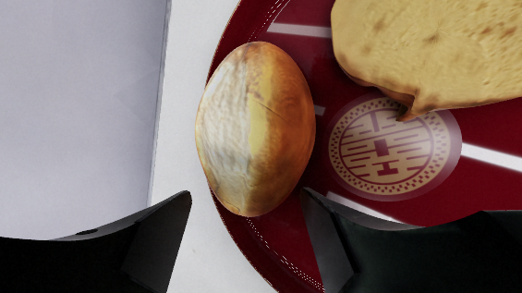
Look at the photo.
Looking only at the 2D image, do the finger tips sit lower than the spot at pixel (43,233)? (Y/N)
N.
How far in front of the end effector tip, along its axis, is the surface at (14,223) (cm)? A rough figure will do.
Roughly 2 cm.
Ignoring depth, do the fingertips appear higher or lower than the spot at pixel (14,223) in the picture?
Higher.
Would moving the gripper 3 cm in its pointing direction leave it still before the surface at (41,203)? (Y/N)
Y.
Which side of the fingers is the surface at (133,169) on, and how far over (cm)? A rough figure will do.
Left by 20 cm.
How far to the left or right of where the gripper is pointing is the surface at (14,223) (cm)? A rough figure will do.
Left by 28 cm.
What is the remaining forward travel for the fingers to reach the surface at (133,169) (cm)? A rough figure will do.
Roughly 13 cm.
